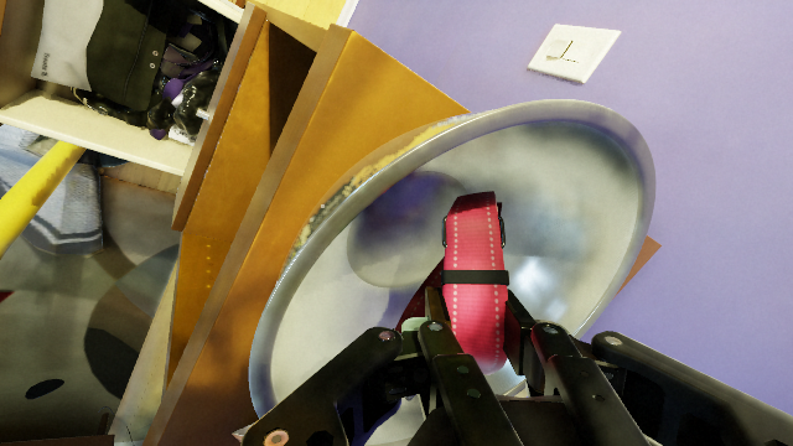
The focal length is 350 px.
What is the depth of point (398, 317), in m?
0.23
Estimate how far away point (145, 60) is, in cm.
61.7
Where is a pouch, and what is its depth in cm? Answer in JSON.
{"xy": [104, 30], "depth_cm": 55.2}
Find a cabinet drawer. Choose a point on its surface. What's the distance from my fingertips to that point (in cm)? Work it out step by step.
Where the fingertips would meet: at (467, 306), depth: about 16.8 cm
Cabinet drawer: at (237, 61), depth: about 45.9 cm
Forward = object depth - fingertip depth = 45.9 - 16.8 = 29.1 cm
Right of the fingertips: about -24.6 cm
Down from the fingertips: about -25.6 cm
Distance = sqrt(forward^2 + right^2 + down^2) = sqrt(29.1^2 + (-24.6)^2 + (-25.6)^2) = 45.9 cm
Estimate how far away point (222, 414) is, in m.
0.23
